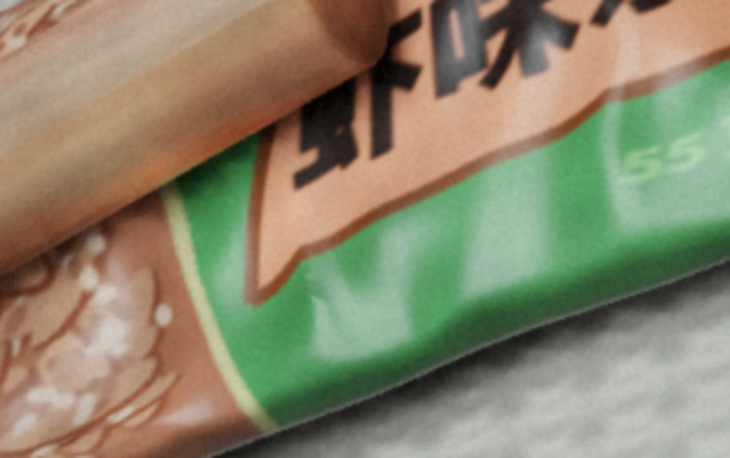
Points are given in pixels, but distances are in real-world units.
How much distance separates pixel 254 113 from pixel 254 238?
0.016m

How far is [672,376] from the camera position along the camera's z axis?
0.475 meters

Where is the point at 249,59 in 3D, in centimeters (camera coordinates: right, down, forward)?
(-1.4, -2.1, 48.7)

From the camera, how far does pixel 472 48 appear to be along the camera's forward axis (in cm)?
49.1

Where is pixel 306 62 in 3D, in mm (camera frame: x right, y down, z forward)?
(-7, -21, 487)

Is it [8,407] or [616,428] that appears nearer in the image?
[616,428]

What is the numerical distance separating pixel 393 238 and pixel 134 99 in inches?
1.51

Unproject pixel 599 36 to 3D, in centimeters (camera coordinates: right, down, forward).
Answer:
(2.9, -2.4, 47.9)

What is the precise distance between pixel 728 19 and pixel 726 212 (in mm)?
26

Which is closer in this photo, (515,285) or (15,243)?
(515,285)

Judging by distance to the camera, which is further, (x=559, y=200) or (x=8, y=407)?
(x=8, y=407)

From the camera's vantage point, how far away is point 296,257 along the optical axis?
0.491 metres

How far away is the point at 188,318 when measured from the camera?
50.0 cm

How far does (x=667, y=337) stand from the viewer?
478 mm

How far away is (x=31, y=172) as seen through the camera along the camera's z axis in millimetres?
502

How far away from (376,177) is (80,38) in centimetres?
4.3

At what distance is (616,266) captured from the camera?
18.47 inches

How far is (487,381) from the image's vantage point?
49.1 cm

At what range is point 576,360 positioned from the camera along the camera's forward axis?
19.07 inches

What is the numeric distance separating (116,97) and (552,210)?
6.0cm

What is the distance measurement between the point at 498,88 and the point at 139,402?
2.45 inches
